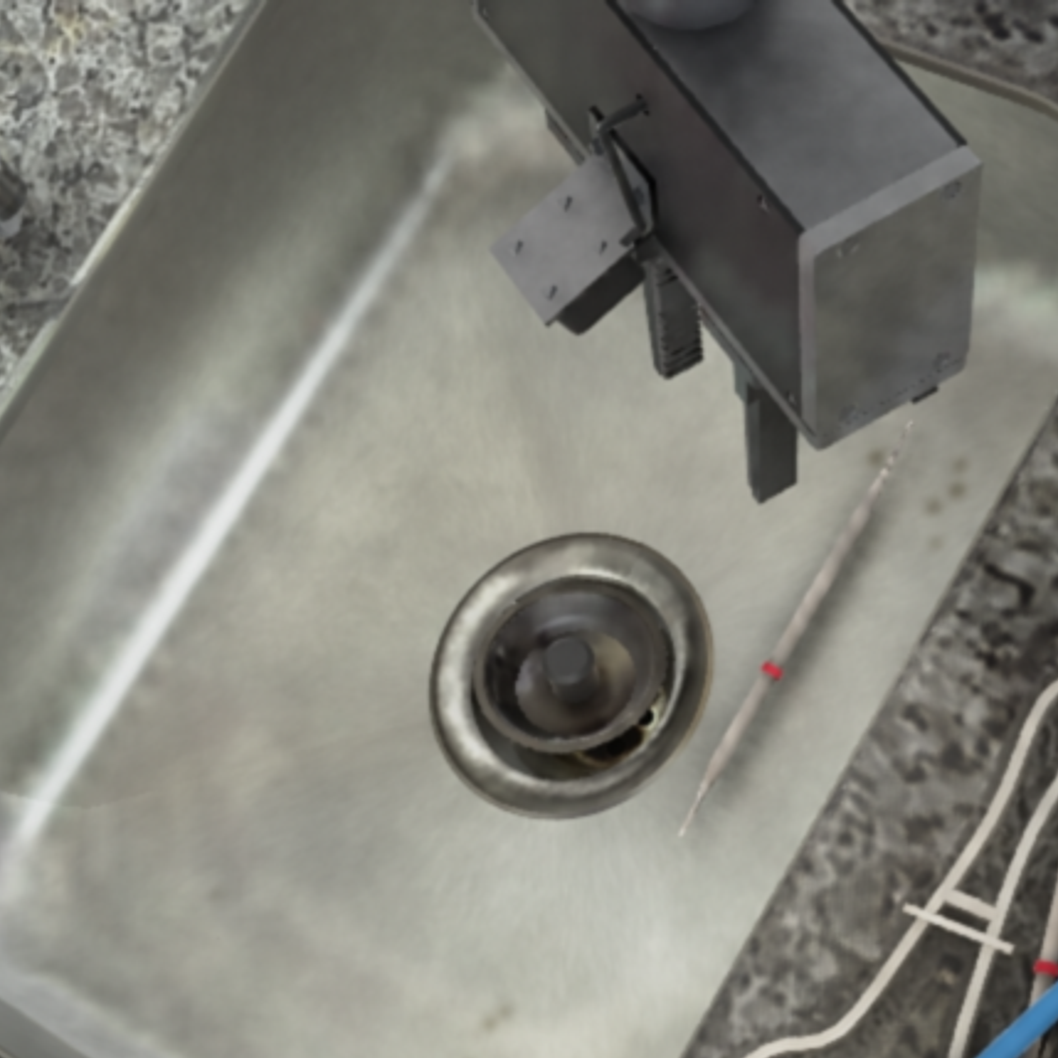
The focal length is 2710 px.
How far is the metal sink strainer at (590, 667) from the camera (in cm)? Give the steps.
Physical size ≈ 6.4 cm
Edge pixels: (474, 667), (665, 667)
Size in pixels = 665 − 474 = 191 px
Distance = focal length × physical size / size in pixels = 2710 × 6.4 / 191 = 90.8 cm
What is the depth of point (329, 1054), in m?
0.858
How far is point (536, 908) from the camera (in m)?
0.862
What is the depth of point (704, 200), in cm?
60.2
